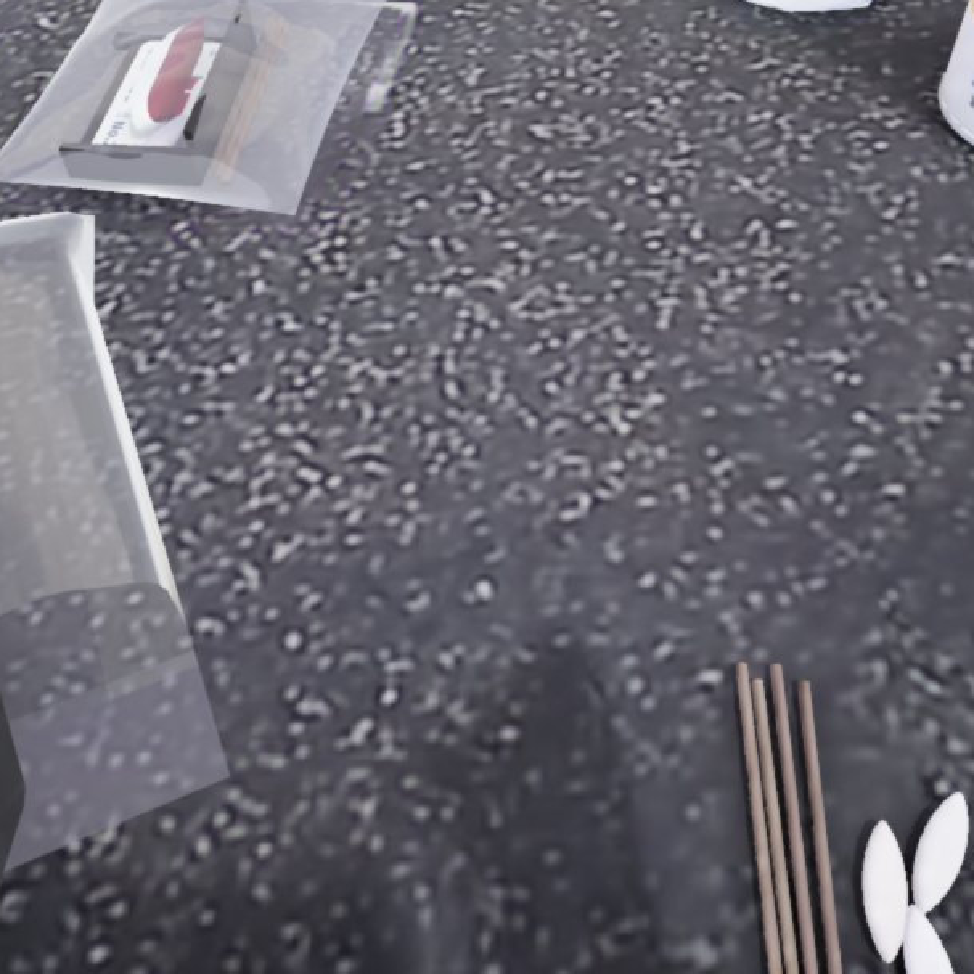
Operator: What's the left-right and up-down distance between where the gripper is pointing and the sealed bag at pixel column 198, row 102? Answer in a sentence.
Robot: The end effector points straight at the sealed bag at pixel column 198, row 102 after shifting 8.7 centimeters left and 0.9 centimeters up.
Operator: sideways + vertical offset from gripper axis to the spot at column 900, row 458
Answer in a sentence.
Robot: In gripper coordinates, pointing the fingers straight at the spot at column 900, row 458 calls for a shift of 7.3 centimeters right and 4.3 centimeters down.
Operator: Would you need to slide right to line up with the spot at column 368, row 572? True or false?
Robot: false
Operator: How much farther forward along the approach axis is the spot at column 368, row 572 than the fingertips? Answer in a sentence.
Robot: Only counting the approach direction, the spot at column 368, row 572 is forward of the fingertip plane by 9.9 centimeters.
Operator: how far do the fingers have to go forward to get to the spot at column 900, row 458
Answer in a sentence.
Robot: Measured along the approach axis, the fingertips are short of the spot at column 900, row 458 by 12.5 centimeters.
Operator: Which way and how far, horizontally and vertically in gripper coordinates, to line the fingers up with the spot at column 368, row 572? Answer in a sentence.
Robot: To line the gripper up with the spot at column 368, row 572 in its own frame, it should move 3.3 centimeters left and 5.5 centimeters down.
